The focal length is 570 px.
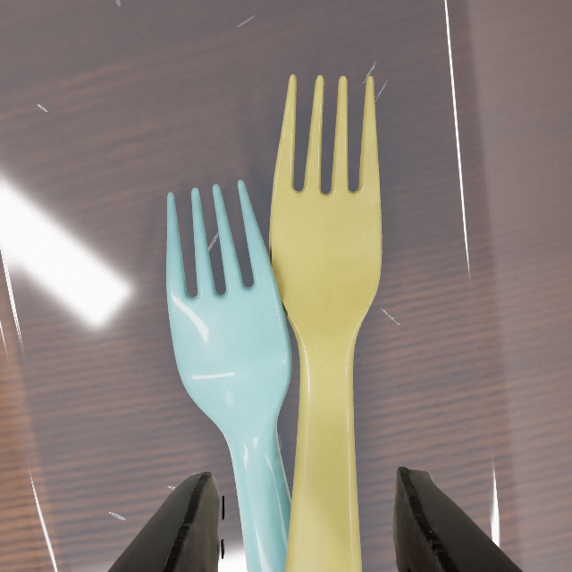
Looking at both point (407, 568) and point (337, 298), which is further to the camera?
point (337, 298)

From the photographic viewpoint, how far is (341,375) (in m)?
0.123

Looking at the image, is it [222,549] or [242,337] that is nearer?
[222,549]

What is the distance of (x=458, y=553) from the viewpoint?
0.207ft

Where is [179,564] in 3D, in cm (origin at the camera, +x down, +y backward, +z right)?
(3.2, -6.4, -1.2)

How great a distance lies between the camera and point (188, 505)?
0.078m

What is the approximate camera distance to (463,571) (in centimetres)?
5.9

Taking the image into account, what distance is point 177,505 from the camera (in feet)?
0.257

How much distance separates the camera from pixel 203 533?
82 millimetres

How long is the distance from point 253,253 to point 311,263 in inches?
0.55

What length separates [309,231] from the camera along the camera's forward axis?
127mm

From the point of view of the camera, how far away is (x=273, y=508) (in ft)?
0.434

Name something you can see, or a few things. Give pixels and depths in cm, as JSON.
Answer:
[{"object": "yellow fork", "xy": [322, 261], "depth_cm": 12.8}]

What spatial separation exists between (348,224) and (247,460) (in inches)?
2.31

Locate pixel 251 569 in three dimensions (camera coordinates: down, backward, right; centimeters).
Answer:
(6.8, -13.6, -0.8)
